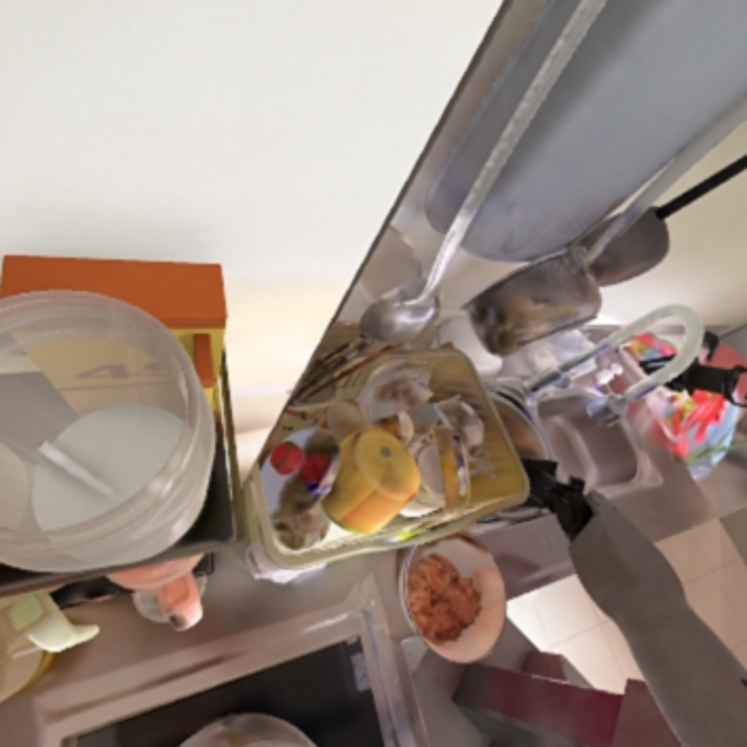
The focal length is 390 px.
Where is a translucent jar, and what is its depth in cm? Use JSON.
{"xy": [3, 393], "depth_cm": 12.0}
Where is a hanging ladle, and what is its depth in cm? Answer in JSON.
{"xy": [395, 319], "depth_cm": 38.2}
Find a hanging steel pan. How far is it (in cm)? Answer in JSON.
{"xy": [539, 285], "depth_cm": 45.1}
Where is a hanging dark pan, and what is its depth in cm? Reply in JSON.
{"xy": [653, 241], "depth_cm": 48.0}
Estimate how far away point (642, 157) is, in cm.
34.9
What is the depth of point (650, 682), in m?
0.475
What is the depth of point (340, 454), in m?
0.579
